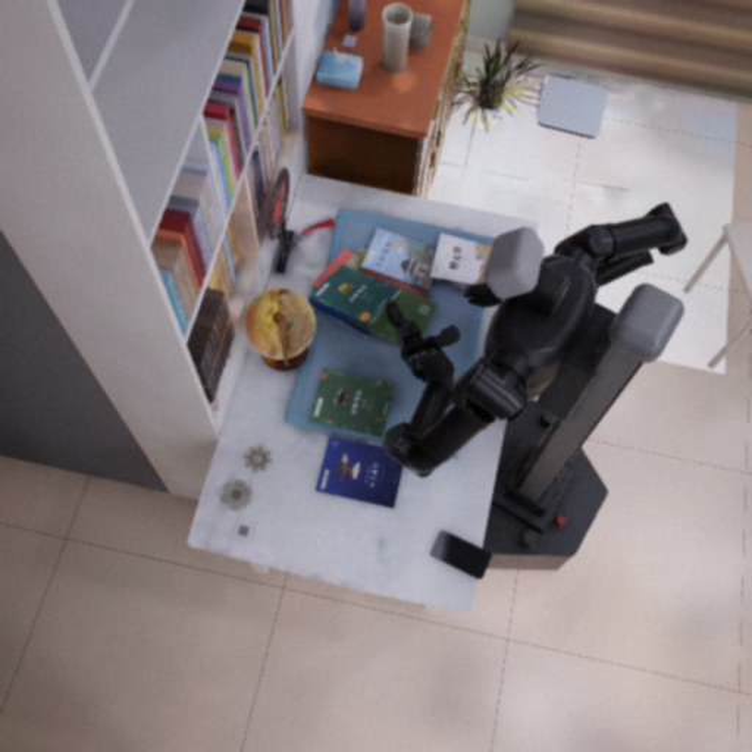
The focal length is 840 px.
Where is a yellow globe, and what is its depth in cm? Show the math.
Location: (290, 332)
Endpoints: (258, 350), (308, 301)
Apparent span = √((308 - 258)² + (350 - 301)²) = 70 px
Physical span ≈ 19.4 cm
Distance = focal length × physical span / apparent span = 840 × 19.4 / 70 = 232.8 cm
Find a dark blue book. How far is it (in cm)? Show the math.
Location: (345, 458)
Endpoints: (323, 463), (399, 480)
Apparent span = √((399 - 323)² + (480 - 463)²) = 78 px
Physical span ≈ 21.9 cm
Distance = focal length × physical span / apparent span = 840 × 21.9 / 78 = 235.8 cm
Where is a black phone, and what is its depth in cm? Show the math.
Location: (456, 548)
Endpoints: (434, 541), (487, 567)
Apparent span = √((487 - 434)² + (567 - 541)²) = 59 px
Physical span ≈ 15.5 cm
Distance = focal length × physical span / apparent span = 840 × 15.5 / 59 = 220.7 cm
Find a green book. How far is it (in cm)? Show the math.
Location: (344, 400)
Endpoints: (316, 393), (388, 410)
Apparent span = √((388 - 316)² + (410 - 393)²) = 74 px
Physical span ≈ 21.8 cm
Distance = focal length × physical span / apparent span = 840 × 21.8 / 74 = 247.5 cm
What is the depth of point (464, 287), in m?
2.628
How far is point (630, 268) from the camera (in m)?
2.256
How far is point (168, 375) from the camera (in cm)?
203.9
